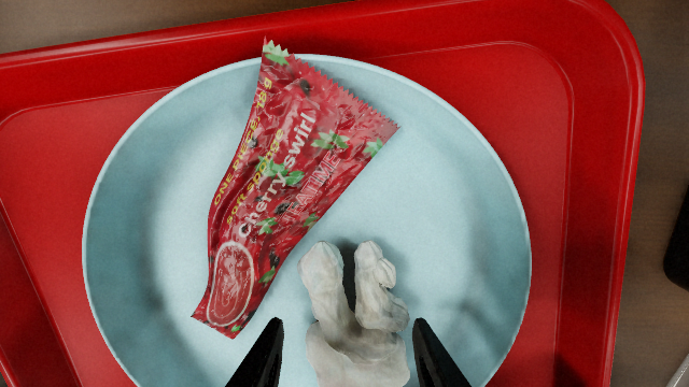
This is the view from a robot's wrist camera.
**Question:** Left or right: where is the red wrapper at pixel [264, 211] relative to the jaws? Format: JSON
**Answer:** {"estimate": "left"}

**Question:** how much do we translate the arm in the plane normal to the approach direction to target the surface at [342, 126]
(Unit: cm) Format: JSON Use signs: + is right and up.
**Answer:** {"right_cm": -0.2, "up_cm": 8.0}

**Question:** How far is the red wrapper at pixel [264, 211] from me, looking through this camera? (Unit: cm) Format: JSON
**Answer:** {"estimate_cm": 10.1}

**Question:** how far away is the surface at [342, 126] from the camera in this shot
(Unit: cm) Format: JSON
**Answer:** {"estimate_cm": 9.7}

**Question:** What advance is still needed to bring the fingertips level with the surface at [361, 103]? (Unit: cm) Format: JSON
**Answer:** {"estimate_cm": 3.6}

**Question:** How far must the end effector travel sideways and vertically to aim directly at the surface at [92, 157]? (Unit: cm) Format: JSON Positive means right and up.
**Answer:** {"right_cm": -11.9, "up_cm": 6.4}

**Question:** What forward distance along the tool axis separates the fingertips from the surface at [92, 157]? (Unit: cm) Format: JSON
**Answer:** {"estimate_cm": 4.3}

